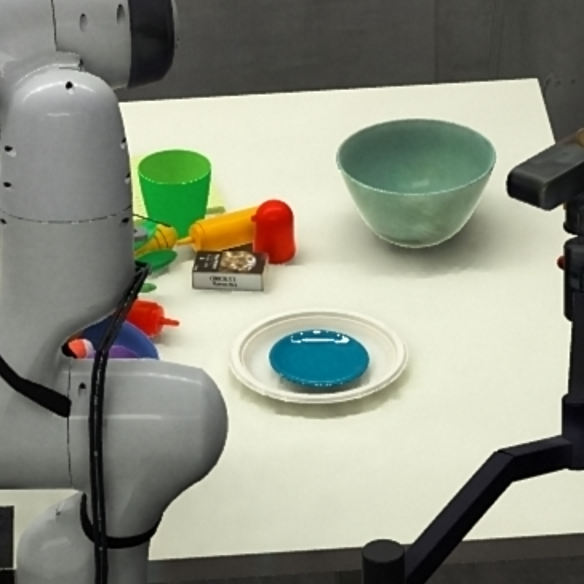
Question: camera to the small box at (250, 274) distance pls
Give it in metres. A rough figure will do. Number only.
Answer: 4.4

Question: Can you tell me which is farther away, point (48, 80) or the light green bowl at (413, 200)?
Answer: light green bowl at (413, 200)

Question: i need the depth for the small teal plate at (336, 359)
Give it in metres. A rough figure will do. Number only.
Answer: 4.3

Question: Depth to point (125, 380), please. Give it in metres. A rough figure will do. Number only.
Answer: 3.6

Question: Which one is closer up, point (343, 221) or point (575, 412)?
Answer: point (575, 412)

